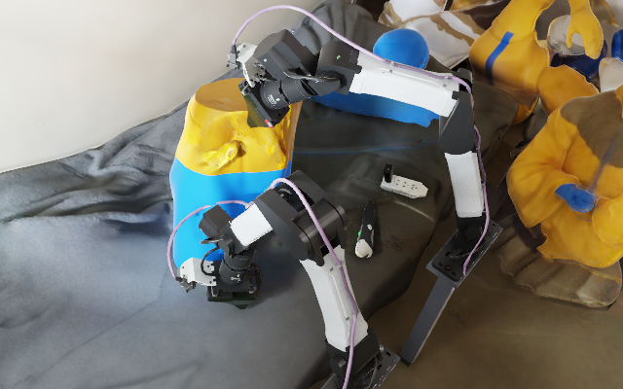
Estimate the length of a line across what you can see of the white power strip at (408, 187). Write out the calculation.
True size ≈ 11.9 cm
Edges: (382, 180), (426, 193)
Apparent size = sqrt((426 - 382)^2 + (193 - 180)^2) = 46 px
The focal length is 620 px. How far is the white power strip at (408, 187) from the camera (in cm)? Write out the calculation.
Depth = focal length * true size / apparent size = 620 * 11.9 / 46 = 160.4 cm
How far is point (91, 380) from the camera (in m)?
1.263
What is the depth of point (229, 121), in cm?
123.4
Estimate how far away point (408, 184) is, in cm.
164.8
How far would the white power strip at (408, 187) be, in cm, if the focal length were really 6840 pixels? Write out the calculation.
Depth = focal length * true size / apparent size = 6840 * 11.9 / 46 = 1769.5 cm
